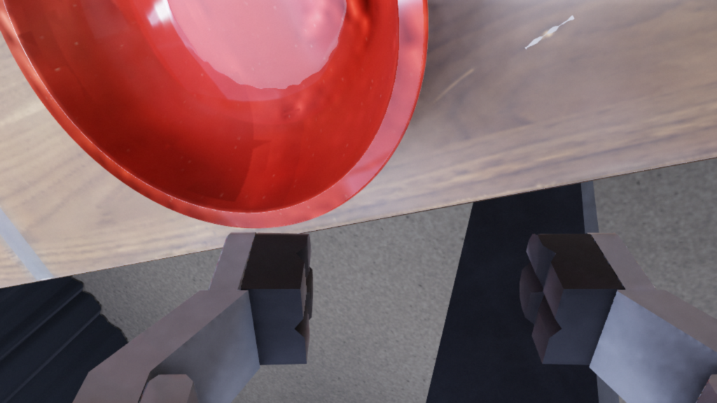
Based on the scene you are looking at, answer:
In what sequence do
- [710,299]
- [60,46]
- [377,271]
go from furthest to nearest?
1. [377,271]
2. [710,299]
3. [60,46]

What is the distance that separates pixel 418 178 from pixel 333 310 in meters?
1.396

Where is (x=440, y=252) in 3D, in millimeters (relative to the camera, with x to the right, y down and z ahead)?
(212, 131, 1352)

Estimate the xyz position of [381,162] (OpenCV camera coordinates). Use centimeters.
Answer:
(0.8, -1.3, 18.2)

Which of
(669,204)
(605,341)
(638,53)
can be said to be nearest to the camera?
(605,341)

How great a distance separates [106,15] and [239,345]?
0.196 metres

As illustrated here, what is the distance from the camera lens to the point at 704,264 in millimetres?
1153

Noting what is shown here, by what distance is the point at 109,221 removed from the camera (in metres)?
0.326

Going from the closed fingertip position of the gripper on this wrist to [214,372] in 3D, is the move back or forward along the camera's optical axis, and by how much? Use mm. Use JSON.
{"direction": "back", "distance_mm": 23}

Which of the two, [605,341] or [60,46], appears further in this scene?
[60,46]

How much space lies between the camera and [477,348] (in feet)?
1.603

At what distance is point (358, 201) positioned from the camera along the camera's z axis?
0.260 meters

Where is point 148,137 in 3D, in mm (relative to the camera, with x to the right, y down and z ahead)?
(-93, -28, 233)

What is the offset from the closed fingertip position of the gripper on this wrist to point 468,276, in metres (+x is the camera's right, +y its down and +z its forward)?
(0.112, 0.074, 0.485)

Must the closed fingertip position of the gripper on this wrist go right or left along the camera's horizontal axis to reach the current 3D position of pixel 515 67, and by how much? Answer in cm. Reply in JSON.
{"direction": "right", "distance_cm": 4.9}

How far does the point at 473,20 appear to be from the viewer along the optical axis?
0.199 metres

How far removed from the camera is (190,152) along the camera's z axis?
236 mm

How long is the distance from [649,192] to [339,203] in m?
1.100

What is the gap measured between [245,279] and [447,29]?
0.153 metres

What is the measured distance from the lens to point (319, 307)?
160.2 cm

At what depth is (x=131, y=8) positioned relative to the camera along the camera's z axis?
228 millimetres

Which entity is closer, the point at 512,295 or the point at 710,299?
the point at 512,295

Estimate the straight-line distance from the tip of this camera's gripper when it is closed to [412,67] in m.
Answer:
0.078

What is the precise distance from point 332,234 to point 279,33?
4.002 feet

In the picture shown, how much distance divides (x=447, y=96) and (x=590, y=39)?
5.7 cm

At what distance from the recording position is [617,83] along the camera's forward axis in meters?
0.195
